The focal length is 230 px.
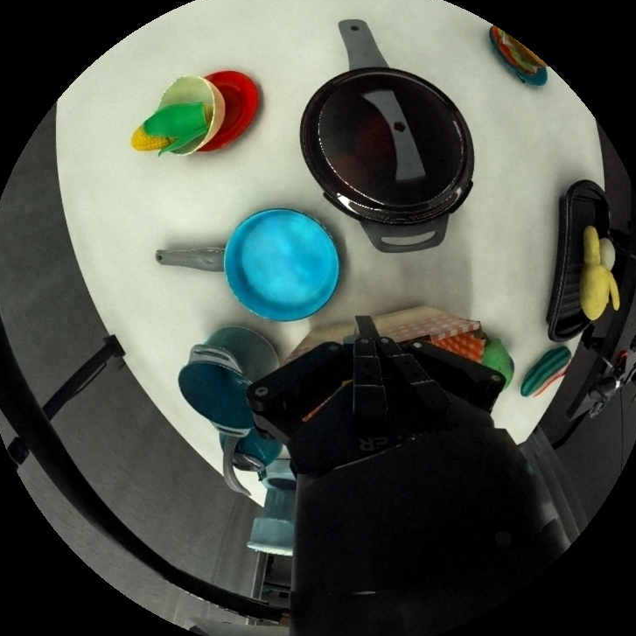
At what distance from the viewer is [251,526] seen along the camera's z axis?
43.45 inches

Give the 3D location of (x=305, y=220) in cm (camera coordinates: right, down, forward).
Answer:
(-1.2, -9.5, 21.7)

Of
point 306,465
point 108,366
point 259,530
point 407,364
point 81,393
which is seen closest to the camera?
point 306,465

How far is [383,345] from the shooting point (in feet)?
0.41

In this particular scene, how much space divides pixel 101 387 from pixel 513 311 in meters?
1.14

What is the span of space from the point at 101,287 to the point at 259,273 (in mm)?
295

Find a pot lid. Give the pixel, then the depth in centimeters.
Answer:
(368, 137), 10.1 centimeters

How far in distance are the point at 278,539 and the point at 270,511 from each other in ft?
0.46

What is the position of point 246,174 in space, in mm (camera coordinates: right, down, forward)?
(-72, -144, 197)

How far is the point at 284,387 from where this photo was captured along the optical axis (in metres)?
0.10

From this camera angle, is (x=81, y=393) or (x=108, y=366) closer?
(x=81, y=393)

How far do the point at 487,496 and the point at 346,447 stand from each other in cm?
4.9

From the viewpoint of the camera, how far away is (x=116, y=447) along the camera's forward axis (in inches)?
20.75

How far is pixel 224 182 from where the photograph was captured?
20.1 centimetres

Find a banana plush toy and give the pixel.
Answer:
(583, 298)

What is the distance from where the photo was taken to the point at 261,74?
0.14m

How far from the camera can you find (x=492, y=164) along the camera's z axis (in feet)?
0.54

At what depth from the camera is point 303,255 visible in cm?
23.5

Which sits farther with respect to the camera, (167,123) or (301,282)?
(301,282)

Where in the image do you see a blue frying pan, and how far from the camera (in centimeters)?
(275,274), 24.6 centimeters
